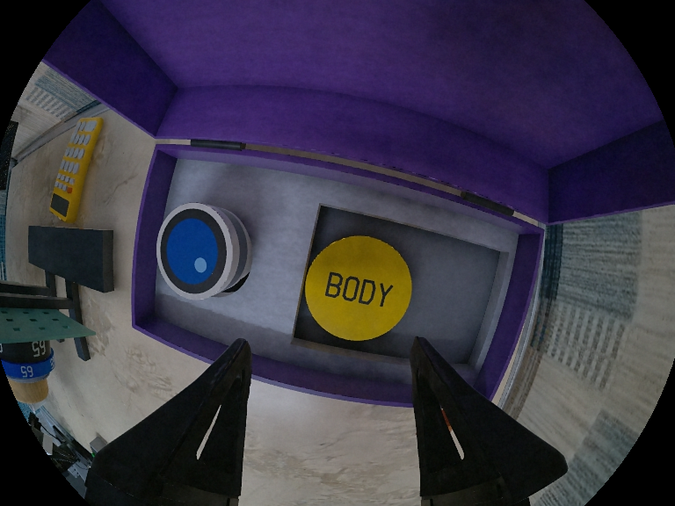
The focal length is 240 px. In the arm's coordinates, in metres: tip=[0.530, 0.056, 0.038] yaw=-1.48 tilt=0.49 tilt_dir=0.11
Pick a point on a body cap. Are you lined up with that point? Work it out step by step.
Body cap: pixel (367, 269)
Where the gripper would land: (333, 319)
Error right in the image: about 0.020 m
Error up in the image: about 0.031 m
Image right, in the arm's axes = (cos(yaw), sin(yaw)) = (cos(-1.48), sin(-1.48)) = (0.091, -0.996)
Image up, in the arm's axes = (-sin(yaw), cos(yaw)) = (0.996, 0.091)
Move = error right * image right + error up * image up = 0.020 * (0.091, -0.996) + 0.031 * (0.996, 0.091) = (0.033, -0.017) m
Target = tip + move = (0.530, 0.056) + (0.033, -0.017) = (0.563, 0.039) m
Length of the move = sqrt(0.033^2 + (-0.017)^2) = 0.037 m
Lined up (within 0.02 m)? 0.037 >= 0.02, so no
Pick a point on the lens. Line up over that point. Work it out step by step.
Lens: pixel (216, 239)
Where the gripper would land: (333, 319)
Error right in the image: about -0.060 m
Error up in the image: about 0.049 m
Image right, in the arm's axes = (cos(yaw), sin(yaw)) = (cos(-1.48), sin(-1.48)) = (0.091, -0.996)
Image up, in the arm's axes = (-sin(yaw), cos(yaw)) = (0.996, 0.091)
Move = error right * image right + error up * image up = -0.060 * (0.091, -0.996) + 0.049 * (0.996, 0.091) = (0.043, 0.064) m
Target = tip + move = (0.530, 0.056) + (0.043, 0.064) = (0.573, 0.120) m
Length of the move = sqrt(0.043^2 + 0.064^2) = 0.077 m
Lined up already (within 0.02 m)? 0.077 >= 0.02, so no
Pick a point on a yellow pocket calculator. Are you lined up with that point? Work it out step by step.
Yellow pocket calculator: pixel (72, 195)
Where the gripper would land: (333, 319)
Error right in the image: about -0.325 m
Error up in the image: about 0.111 m
Image right, in the arm's axes = (cos(yaw), sin(yaw)) = (cos(-1.48), sin(-1.48)) = (0.091, -0.996)
Image up, in the arm's axes = (-sin(yaw), cos(yaw)) = (0.996, 0.091)
Move = error right * image right + error up * image up = -0.325 * (0.091, -0.996) + 0.111 * (0.996, 0.091) = (0.081, 0.334) m
Target = tip + move = (0.530, 0.056) + (0.081, 0.334) = (0.611, 0.390) m
Length of the move = sqrt(0.081^2 + 0.334^2) = 0.344 m
Lined up (within 0.02 m)? 0.344 >= 0.02, so no
